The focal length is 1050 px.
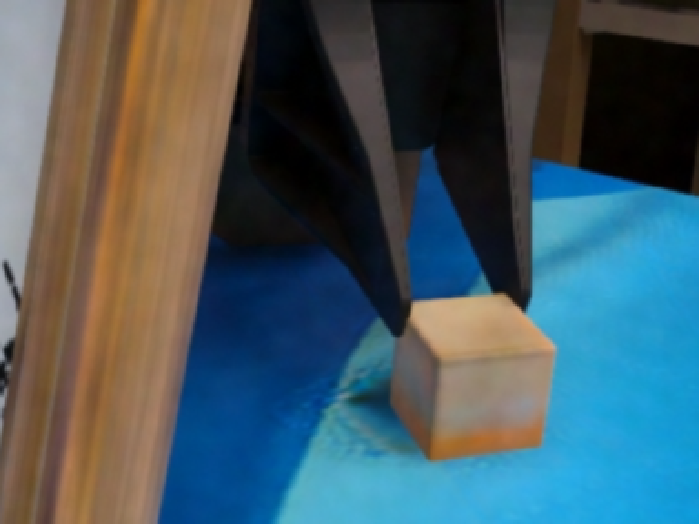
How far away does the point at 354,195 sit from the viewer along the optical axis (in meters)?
0.271

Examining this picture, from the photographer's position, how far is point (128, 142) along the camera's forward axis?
0.141 meters

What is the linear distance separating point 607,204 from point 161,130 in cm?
32.3

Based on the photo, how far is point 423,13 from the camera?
0.962ft

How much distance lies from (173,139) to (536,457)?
14.3cm

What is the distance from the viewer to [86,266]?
14.7cm

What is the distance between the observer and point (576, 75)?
1234mm

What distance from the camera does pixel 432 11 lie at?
0.294 meters

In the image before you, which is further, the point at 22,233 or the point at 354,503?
the point at 354,503

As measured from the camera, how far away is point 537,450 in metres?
0.255

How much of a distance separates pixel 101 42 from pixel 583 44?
1143 millimetres

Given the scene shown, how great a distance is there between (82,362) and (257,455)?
115 millimetres

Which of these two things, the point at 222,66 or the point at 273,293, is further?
the point at 273,293

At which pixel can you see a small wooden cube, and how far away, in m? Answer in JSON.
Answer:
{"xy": [446, 361], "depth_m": 0.237}

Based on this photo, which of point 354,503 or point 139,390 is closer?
point 139,390

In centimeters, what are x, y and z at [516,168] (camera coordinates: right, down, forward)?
(4.2, -2.4, 26.4)

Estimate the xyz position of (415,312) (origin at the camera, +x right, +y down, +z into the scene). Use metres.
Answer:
(0.016, 0.012, 0.257)

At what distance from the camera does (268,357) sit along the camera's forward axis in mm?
303
